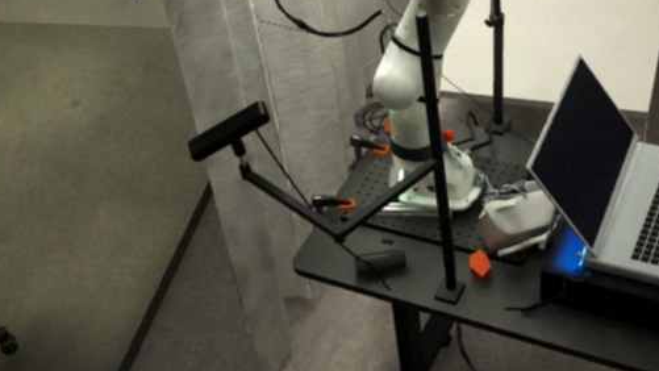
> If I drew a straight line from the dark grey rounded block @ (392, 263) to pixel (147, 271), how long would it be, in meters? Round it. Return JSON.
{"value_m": 1.6}
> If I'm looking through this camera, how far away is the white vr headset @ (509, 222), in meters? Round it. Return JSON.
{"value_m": 2.2}
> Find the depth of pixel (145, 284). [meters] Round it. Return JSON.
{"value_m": 3.6}
